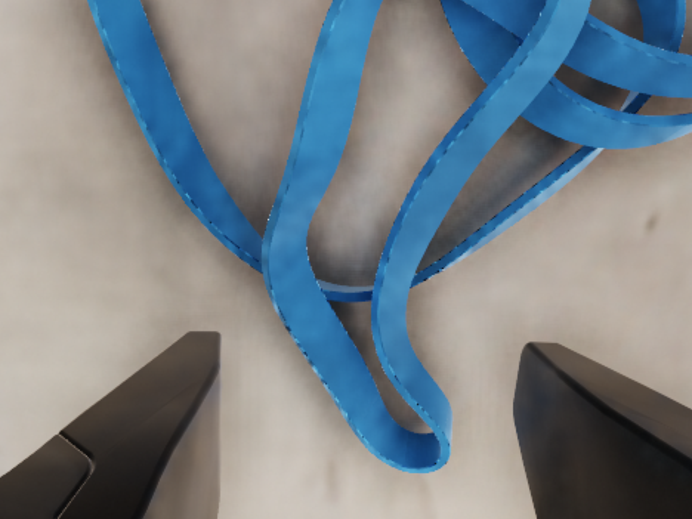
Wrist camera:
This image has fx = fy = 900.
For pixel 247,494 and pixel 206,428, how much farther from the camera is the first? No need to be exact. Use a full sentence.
The extra depth of pixel 247,494 over pixel 206,428 is 4cm.
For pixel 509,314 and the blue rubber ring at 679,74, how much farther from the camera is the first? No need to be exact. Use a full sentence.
The extra depth of pixel 509,314 over the blue rubber ring at 679,74 is 3cm.
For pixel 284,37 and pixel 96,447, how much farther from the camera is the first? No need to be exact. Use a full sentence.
The extra depth of pixel 284,37 over pixel 96,447 is 3cm.
